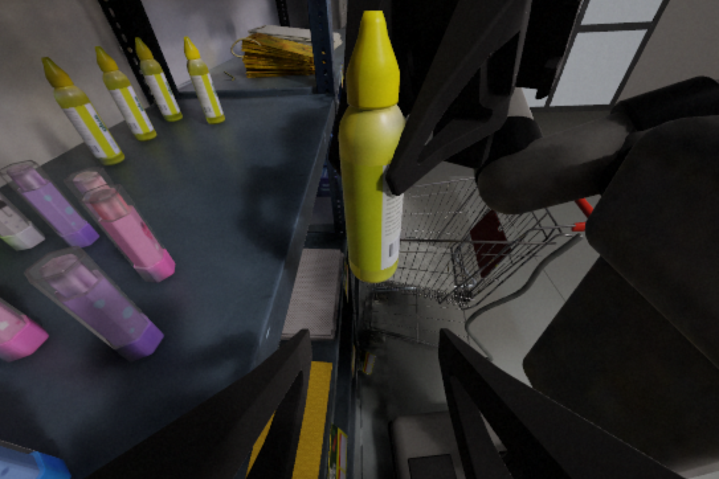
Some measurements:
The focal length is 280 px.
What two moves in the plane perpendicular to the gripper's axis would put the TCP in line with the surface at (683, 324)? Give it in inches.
8.9 in right, then 2.2 in down
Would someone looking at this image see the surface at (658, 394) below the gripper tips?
yes
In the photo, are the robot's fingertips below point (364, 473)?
no
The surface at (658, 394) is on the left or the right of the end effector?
right
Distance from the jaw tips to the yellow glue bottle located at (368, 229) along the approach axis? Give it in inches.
around 1.4 in
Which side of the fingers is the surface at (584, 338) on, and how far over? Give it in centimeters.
25.2 cm right
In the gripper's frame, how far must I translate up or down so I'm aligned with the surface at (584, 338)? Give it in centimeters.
15.4 cm down
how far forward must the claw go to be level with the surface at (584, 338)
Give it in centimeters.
around 18.2 cm
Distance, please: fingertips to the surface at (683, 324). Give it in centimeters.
around 24.7 cm
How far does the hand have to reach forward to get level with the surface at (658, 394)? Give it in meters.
around 0.103 m
